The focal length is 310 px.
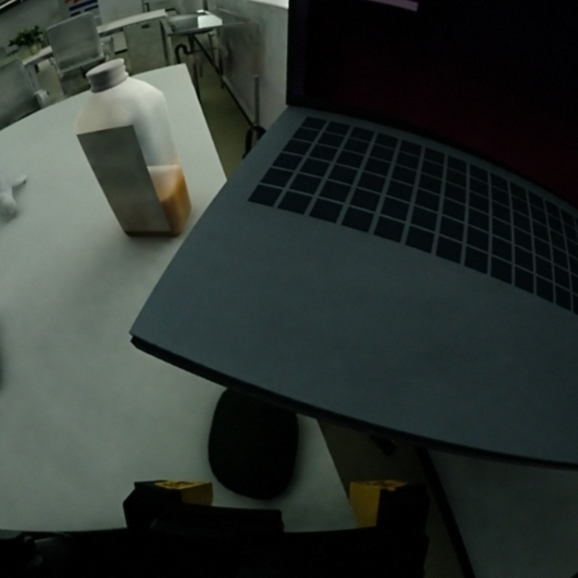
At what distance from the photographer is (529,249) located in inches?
6.90

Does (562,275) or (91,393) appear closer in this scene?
(562,275)

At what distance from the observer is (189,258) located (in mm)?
173

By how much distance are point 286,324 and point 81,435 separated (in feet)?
0.804

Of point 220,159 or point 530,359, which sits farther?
point 220,159

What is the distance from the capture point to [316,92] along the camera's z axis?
227mm

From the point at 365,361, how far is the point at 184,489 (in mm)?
115

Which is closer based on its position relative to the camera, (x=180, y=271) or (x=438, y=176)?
(x=180, y=271)

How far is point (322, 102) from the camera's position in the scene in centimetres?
23.3

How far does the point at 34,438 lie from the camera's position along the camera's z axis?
21.3 centimetres

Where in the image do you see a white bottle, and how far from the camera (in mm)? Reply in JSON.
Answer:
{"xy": [154, 177], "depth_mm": 277}

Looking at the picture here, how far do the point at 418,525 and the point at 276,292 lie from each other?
0.142 m

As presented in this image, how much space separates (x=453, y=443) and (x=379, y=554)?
70mm

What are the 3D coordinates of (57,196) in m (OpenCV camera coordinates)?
(-0.396, -0.164, 0.405)

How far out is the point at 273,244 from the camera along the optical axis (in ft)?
0.579

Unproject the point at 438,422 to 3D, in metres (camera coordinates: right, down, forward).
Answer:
(0.075, 0.066, 0.131)

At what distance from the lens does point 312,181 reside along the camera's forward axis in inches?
7.78

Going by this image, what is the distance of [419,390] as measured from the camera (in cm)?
13.9
